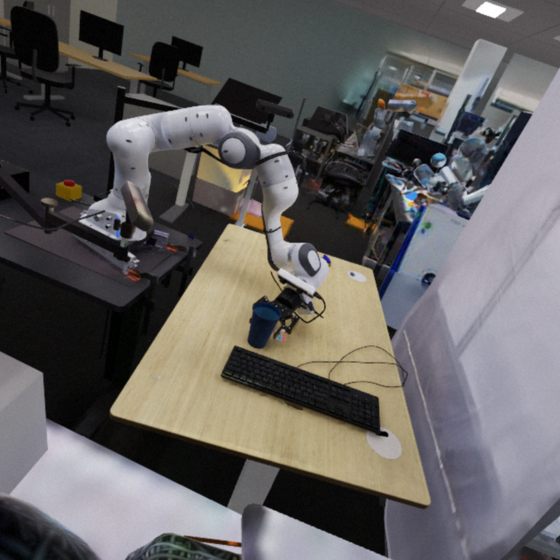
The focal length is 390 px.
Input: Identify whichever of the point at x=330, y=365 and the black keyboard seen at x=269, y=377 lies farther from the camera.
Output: The point at x=330, y=365 is farther.
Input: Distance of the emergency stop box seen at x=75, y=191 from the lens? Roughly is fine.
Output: Its depth is about 1.57 metres.
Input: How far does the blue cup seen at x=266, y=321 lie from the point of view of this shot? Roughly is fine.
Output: Somewhere near 1.10 metres.
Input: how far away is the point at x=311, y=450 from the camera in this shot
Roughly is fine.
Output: It's about 0.91 metres away.
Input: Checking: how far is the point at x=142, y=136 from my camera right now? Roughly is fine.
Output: Looks like 1.12 metres.
